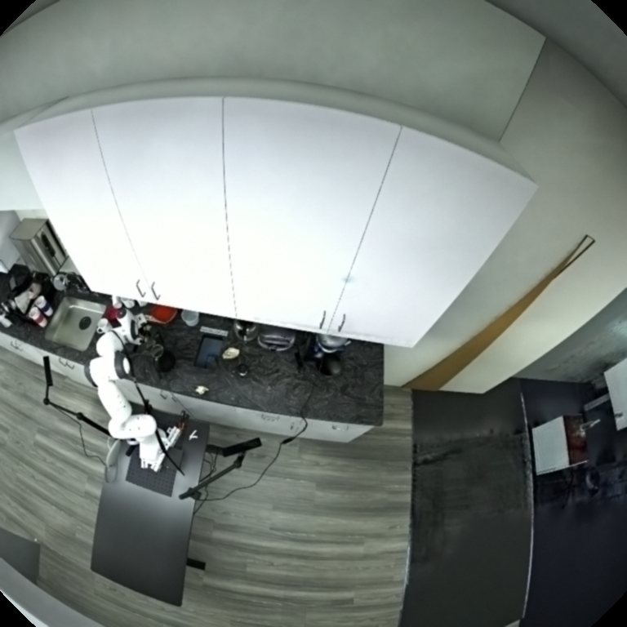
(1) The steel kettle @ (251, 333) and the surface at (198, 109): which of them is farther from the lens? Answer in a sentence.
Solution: Comparing how far the steel kettle @ (251, 333) and the surface at (198, 109) are from the camera, the farther is the steel kettle @ (251, 333).
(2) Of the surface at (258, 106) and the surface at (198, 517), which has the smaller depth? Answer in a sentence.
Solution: Of the surface at (258, 106) and the surface at (198, 517), the lower depth value goes to the surface at (258, 106).
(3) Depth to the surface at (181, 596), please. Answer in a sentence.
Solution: From the viewpoint of this photo, the surface at (181, 596) is 0.92 m away.
